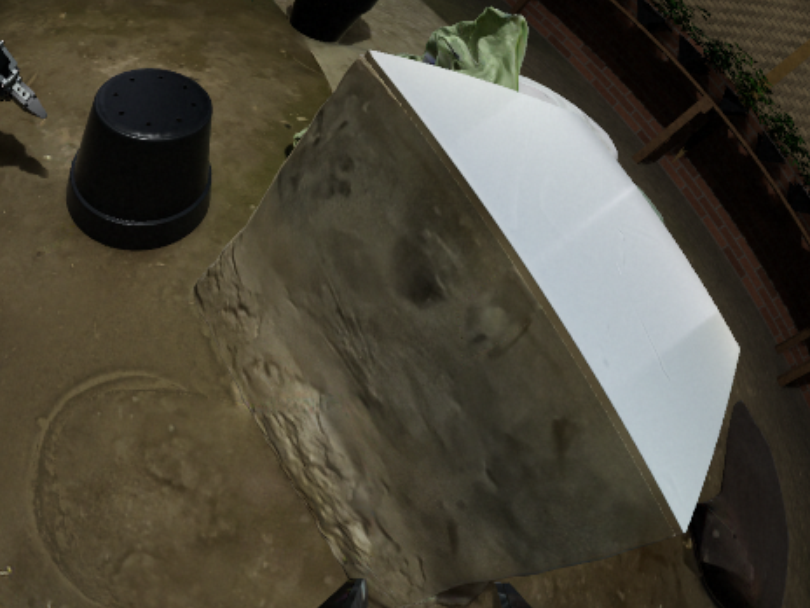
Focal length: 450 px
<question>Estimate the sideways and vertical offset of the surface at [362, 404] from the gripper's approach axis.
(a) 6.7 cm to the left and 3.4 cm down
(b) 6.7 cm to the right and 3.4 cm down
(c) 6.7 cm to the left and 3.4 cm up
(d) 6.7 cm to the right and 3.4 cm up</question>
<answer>a</answer>
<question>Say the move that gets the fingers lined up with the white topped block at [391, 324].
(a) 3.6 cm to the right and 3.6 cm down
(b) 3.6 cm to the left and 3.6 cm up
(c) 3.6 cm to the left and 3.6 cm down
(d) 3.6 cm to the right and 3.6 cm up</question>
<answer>b</answer>
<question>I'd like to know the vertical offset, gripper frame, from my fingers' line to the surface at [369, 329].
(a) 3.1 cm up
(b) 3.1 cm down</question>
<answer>a</answer>
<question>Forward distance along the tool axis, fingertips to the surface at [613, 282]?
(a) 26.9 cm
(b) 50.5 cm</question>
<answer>a</answer>
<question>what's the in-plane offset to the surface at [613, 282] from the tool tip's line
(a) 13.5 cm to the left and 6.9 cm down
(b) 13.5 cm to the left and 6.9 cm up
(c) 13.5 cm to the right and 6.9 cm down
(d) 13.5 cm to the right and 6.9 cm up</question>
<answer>d</answer>
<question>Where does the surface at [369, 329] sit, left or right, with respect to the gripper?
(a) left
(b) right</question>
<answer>a</answer>
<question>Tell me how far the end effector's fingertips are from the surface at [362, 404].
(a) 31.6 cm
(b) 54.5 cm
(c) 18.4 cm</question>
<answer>a</answer>
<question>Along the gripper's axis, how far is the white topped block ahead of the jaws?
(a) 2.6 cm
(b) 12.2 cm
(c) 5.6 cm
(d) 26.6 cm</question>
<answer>d</answer>
